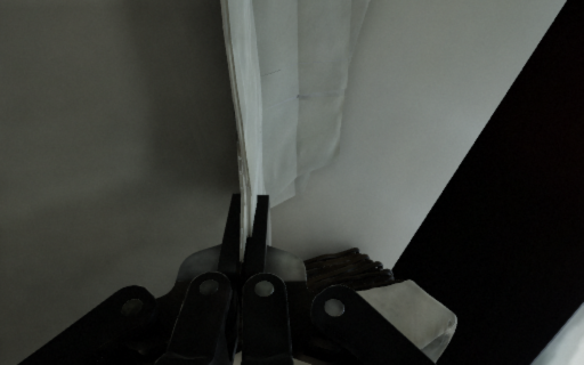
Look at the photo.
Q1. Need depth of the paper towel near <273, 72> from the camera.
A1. 0.161 m

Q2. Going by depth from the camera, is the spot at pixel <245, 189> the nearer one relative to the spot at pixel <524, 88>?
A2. yes

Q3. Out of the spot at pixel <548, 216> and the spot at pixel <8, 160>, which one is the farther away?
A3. the spot at pixel <548, 216>

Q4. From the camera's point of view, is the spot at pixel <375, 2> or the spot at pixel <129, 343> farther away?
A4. the spot at pixel <375, 2>

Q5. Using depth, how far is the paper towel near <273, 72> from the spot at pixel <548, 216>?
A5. 0.739 m

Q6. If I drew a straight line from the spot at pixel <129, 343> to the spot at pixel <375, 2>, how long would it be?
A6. 0.179 m

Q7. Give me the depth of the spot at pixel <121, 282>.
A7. 0.187 m

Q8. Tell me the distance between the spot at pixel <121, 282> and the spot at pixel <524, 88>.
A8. 0.824 m

